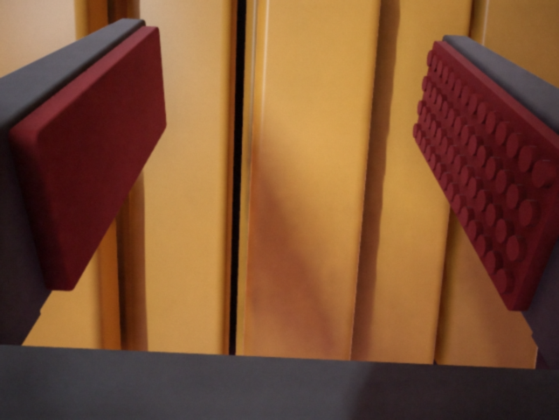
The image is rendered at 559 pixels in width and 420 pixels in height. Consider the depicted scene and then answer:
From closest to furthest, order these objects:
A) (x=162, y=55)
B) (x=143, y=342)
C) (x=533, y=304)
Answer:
(x=533, y=304)
(x=162, y=55)
(x=143, y=342)

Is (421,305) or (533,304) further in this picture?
(421,305)

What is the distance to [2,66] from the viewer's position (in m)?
0.129

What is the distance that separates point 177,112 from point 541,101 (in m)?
0.111

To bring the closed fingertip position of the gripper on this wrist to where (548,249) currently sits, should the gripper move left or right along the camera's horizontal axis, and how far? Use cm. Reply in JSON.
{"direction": "right", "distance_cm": 2.9}

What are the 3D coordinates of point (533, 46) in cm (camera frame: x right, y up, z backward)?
(7.6, 4.9, -14.7)

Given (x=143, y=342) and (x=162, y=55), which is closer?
(x=162, y=55)

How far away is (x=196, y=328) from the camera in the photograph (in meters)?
0.167

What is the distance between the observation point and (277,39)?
127 mm

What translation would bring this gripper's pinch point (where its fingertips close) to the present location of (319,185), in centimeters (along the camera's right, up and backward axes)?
(0.8, -2.0, -3.0)

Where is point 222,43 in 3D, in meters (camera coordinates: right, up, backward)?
(-0.017, 0.050, -0.147)

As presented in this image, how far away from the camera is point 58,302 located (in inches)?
5.66

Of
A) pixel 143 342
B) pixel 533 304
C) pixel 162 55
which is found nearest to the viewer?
pixel 533 304

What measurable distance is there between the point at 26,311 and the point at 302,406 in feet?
0.146

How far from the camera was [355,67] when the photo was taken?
0.129m

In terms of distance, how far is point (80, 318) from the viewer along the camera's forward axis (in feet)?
0.475

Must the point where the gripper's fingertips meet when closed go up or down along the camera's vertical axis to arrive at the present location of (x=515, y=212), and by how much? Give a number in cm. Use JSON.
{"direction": "down", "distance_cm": 2.7}

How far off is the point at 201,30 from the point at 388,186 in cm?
7.5

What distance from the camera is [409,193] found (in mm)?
157

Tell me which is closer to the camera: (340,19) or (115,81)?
(115,81)

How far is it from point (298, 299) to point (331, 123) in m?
0.051

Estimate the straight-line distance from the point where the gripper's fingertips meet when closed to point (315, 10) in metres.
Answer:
0.032

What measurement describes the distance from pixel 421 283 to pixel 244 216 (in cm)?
6.2

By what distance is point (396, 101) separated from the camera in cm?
15.1

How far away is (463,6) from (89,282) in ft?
0.444

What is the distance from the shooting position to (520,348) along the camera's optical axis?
0.551 feet

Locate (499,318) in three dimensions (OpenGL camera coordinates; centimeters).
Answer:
(7.4, -3.6, -16.6)
